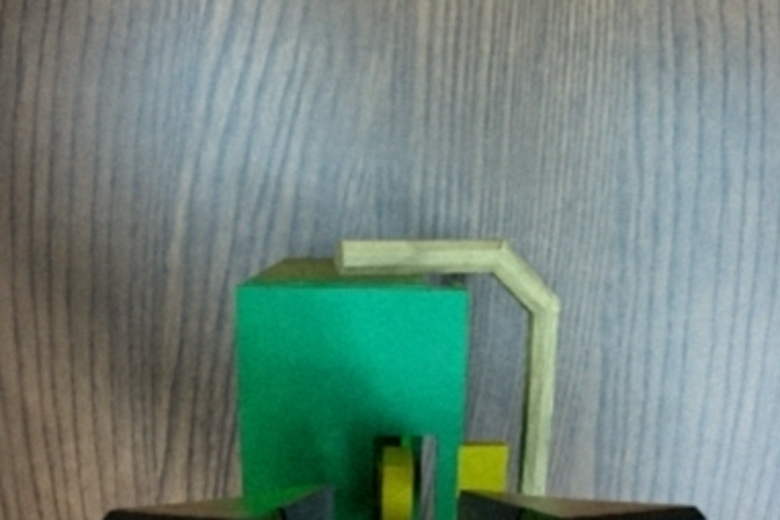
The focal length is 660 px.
vertical offset, wrist-cam image, gripper line to the green box near (357,385)
A: 3 centimetres up
B: 3 centimetres down
A
In the gripper's own coordinates, how far up or down is point (383,207) from its approach axis?
A: 7 centimetres down
B: 7 centimetres up
B
find the forward offset of point (383,207) from the fingertips along the tool axis
A: 9 centimetres
B: 15 centimetres
A
